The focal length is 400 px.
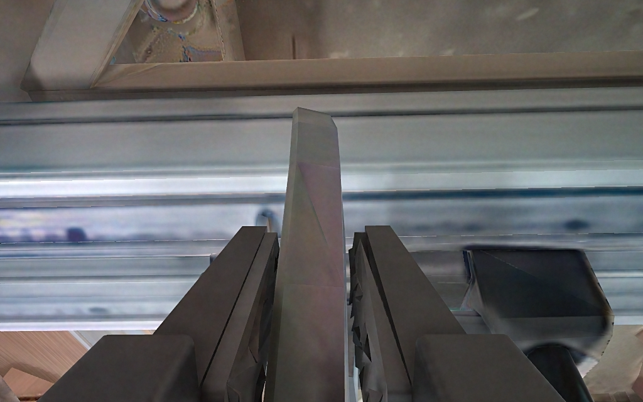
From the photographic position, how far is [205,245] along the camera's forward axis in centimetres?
16.2

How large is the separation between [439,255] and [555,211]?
0.156 feet

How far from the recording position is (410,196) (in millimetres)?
156

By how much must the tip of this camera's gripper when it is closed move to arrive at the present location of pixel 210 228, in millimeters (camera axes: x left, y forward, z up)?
(44, 89, 1)

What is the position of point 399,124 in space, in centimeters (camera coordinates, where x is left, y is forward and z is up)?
(-3.3, 16.9, 3.2)

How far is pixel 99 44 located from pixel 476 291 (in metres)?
0.220

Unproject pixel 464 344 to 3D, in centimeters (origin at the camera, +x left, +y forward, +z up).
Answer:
(-1.1, 3.0, -1.1)

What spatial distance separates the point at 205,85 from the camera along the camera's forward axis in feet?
0.750

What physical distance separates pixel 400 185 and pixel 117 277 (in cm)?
13.8

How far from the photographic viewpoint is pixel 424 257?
160 mm

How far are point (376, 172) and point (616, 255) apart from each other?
0.406 feet

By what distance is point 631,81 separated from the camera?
22.3cm

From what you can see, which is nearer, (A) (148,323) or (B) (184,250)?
(B) (184,250)

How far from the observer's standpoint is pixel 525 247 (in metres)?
0.159

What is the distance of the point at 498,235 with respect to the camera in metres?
0.160

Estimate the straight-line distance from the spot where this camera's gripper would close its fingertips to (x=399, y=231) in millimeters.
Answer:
94

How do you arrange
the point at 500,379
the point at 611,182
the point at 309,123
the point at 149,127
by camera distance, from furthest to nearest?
the point at 149,127 → the point at 611,182 → the point at 309,123 → the point at 500,379

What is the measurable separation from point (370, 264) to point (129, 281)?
16.2 centimetres

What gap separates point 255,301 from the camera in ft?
0.156

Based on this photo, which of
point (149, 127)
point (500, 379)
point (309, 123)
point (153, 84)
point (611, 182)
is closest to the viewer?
point (500, 379)

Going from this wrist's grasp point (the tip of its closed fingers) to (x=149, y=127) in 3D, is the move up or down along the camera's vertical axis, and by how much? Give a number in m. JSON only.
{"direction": "up", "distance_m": 0.044}

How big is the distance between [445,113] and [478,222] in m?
0.050

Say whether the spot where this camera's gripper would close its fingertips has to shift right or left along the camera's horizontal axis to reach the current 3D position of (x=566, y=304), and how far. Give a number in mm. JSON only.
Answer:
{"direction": "right", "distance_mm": 88}

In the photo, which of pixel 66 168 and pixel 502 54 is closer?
pixel 66 168

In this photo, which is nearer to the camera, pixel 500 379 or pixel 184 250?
pixel 500 379

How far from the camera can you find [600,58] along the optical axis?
242mm

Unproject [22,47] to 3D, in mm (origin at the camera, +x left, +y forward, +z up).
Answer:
(175, 235, 90)
